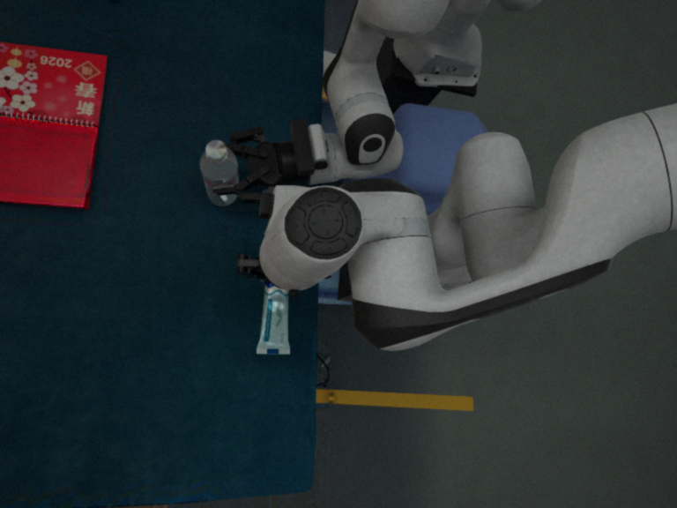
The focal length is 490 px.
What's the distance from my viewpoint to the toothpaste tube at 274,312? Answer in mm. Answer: About 747 millimeters.
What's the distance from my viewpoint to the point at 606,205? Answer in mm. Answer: About 416 millimeters.
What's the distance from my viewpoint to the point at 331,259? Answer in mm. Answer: About 449 millimeters.
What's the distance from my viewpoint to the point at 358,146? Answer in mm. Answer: About 800 millimeters.
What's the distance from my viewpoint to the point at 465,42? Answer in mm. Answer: About 1062 millimeters.
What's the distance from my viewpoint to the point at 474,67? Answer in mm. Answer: About 1120 millimeters.
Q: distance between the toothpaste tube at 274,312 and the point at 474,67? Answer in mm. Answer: About 759 millimeters apart.
